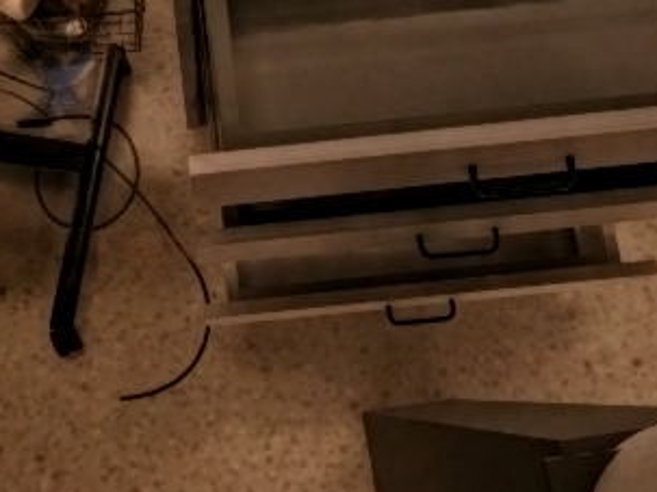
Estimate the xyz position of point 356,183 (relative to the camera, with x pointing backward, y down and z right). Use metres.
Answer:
(-0.877, -0.060, 0.025)

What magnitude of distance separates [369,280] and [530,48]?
1.483 feet

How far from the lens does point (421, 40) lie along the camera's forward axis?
36.25 inches

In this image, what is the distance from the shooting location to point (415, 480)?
1.15 meters

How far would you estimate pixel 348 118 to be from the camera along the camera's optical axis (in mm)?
900

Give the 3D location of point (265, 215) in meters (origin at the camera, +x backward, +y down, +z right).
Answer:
(-1.033, -0.035, -0.071)

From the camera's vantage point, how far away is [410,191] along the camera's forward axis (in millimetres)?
1150

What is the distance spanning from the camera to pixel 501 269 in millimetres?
1311

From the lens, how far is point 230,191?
2.760 ft

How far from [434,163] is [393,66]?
0.13 m

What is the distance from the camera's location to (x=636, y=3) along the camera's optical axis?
3.123ft

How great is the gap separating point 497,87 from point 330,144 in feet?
0.75

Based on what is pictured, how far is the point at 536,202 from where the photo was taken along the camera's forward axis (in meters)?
1.05

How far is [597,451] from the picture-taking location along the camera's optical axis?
64.4 centimetres

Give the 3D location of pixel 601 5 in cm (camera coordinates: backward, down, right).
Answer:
(-94.8, -24.0, 26.8)
